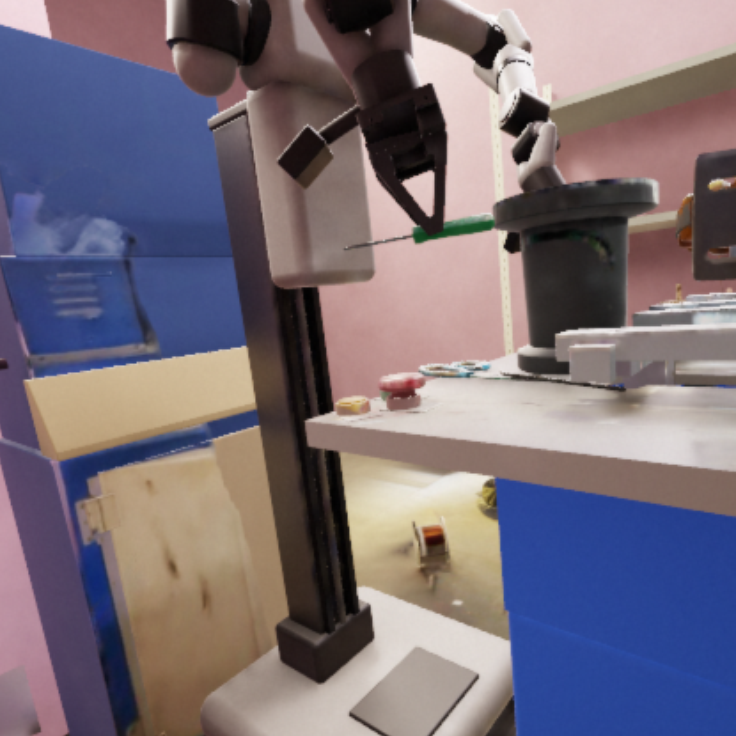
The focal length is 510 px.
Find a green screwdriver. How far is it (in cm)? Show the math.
Pixel: (467, 222)
Edge pixels: (344, 249), (494, 220)
Size in the image = sqrt((494 - 344)**2 + (249 - 220)**2) = 153 px
True size ~ 13.6 cm
Depth = focal length * true size / size in the image = 510 * 13.6 / 153 = 45.3 cm
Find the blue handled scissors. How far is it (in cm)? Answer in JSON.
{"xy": [463, 371], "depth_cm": 54.5}
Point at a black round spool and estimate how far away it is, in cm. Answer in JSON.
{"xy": [554, 233], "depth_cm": 49.1}
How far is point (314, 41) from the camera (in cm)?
70.5
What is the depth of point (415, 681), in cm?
94.1
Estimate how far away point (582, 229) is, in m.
0.482
